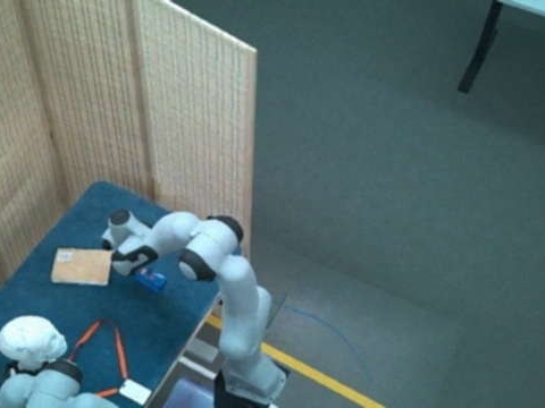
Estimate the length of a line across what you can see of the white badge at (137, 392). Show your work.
True size ≈ 9.4 cm
Endpoints: (123, 385), (147, 398)
Apparent size = √((147 - 123)² + (398 - 385)²) = 27 px
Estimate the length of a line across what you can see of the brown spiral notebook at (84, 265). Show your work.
True size ≈ 21.2 cm
Endpoints: (53, 264), (109, 267)
Apparent size = √((109 - 53)² + (267 - 264)²) = 56 px
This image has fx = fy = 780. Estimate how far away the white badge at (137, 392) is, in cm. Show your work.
Depth = focal length · true size / apparent size = 780 · 9.4 / 27 = 271.6 cm
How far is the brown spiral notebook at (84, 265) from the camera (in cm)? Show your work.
Depth = focal length · true size / apparent size = 780 · 21.2 / 56 = 295.3 cm
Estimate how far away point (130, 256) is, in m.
2.428
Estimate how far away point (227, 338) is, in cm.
235.5
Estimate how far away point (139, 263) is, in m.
2.426
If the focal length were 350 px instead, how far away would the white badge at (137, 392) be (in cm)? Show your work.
Depth = focal length · true size / apparent size = 350 · 9.4 / 27 = 121.9 cm
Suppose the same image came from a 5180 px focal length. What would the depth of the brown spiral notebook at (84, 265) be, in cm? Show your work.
Depth = focal length · true size / apparent size = 5180 · 21.2 / 56 = 1961.0 cm
